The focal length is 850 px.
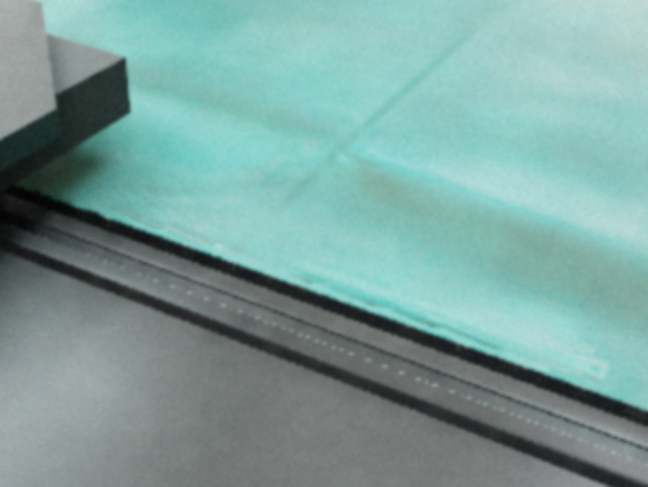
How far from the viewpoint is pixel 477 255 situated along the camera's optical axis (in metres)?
0.268

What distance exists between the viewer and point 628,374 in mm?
227

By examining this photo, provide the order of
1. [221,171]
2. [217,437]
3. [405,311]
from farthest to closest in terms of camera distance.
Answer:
[221,171]
[405,311]
[217,437]

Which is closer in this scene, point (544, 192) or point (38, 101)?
point (38, 101)

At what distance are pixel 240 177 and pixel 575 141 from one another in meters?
0.134

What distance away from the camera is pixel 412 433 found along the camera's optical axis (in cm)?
21.1

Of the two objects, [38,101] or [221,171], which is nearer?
[38,101]

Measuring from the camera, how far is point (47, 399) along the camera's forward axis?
0.213m

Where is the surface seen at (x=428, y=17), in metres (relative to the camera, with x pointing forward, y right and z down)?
(0.431, 0.053, -0.113)

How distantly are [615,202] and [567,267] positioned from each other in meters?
0.048

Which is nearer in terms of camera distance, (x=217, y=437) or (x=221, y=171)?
(x=217, y=437)

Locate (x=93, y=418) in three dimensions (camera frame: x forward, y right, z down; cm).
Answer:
(20.9, -5.7, 4.4)

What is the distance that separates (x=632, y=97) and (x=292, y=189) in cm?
17.0

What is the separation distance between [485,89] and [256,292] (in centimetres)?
17.1

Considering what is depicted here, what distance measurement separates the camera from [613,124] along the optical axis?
1.139 ft

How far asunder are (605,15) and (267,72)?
0.643 feet

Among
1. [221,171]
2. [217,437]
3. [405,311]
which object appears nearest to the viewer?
[217,437]

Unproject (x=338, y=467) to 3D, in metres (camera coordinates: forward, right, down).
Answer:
(0.201, 0.004, 0.054)

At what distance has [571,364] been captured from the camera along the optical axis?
0.229 metres

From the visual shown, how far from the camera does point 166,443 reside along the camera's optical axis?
0.204m

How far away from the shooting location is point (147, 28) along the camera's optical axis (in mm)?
399

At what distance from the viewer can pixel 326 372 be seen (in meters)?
0.226

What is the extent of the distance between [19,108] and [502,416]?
160mm
